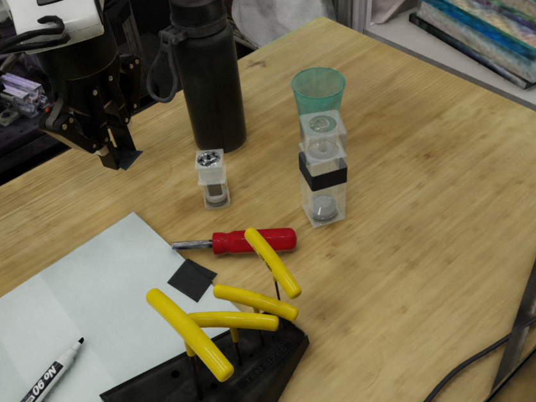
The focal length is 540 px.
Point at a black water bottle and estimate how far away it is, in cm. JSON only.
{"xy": [216, 112], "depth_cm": 75.6}
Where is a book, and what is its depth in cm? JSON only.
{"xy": [524, 61], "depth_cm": 92.1}
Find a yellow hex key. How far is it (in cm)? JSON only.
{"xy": [270, 320], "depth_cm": 46.6}
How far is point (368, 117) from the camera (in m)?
0.85
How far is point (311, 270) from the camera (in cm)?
65.3
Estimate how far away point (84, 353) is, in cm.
59.6
